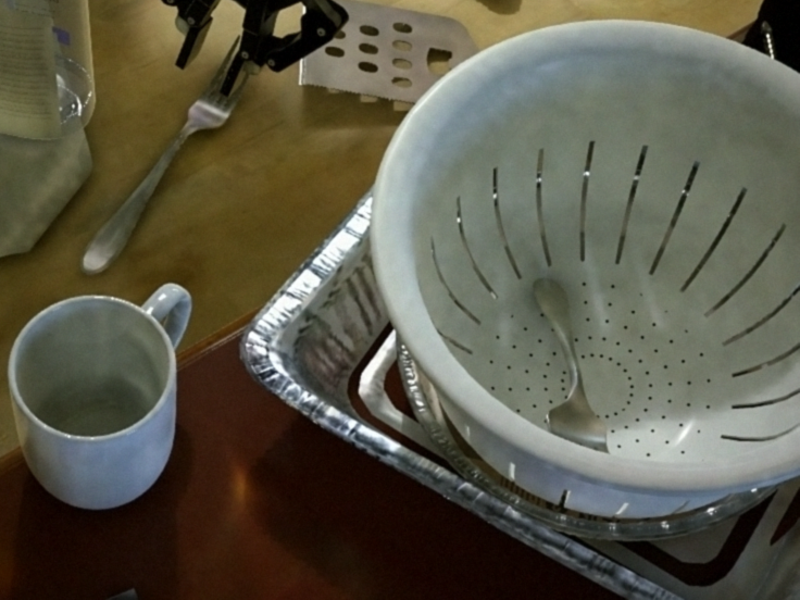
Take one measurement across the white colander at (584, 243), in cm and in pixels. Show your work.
Actual size ≈ 25.0 cm
Endpoints: (584, 21), (584, 512)
Size in pixels = 512 − 21 = 491 px
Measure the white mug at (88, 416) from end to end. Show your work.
Actual size ≈ 11.1 cm
Endpoints: (76, 506), (105, 295)
Size in pixels = √((105 − 76)² + (506 − 295)²) = 213 px
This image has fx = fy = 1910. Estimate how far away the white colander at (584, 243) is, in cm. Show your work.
Distance from the camera = focal length × actual size / size in pixels = 1910 × 25.0 / 491 = 97.3 cm
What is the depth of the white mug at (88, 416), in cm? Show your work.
Distance from the camera = focal length × actual size / size in pixels = 1910 × 11.1 / 213 = 99.5 cm
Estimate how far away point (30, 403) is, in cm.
99.6
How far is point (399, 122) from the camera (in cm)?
134.4
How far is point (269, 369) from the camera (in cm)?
99.0
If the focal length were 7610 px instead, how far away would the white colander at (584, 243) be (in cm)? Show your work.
Distance from the camera = focal length × actual size / size in pixels = 7610 × 25.0 / 491 = 387.5 cm
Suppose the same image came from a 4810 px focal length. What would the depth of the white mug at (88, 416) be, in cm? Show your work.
Distance from the camera = focal length × actual size / size in pixels = 4810 × 11.1 / 213 = 250.7 cm
